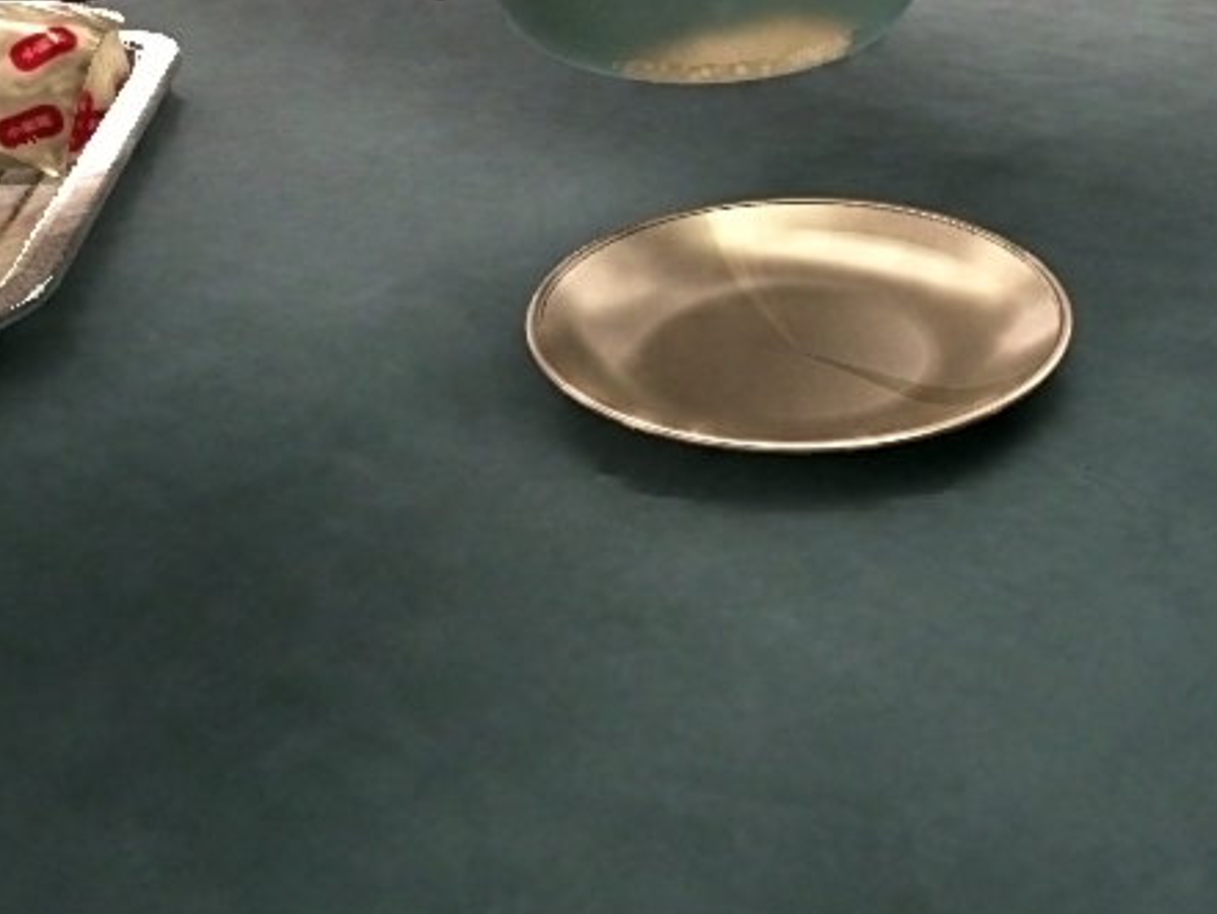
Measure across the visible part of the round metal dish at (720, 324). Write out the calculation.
Physical size ≈ 13.4 cm
Endpoints: (527, 324), (1073, 324)
Size in the image = 1073 − 527 = 546 px
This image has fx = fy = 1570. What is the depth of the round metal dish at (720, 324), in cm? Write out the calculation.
Depth = focal length × physical size ÷ size in the image = 1570 × 13.4 ÷ 546 = 38.5 cm
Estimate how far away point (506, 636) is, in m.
0.306
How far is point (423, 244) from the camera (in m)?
0.463
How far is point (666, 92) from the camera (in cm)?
57.3
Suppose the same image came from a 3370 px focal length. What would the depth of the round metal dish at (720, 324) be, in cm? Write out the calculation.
Depth = focal length × physical size ÷ size in the image = 3370 × 13.4 ÷ 546 = 82.7 cm
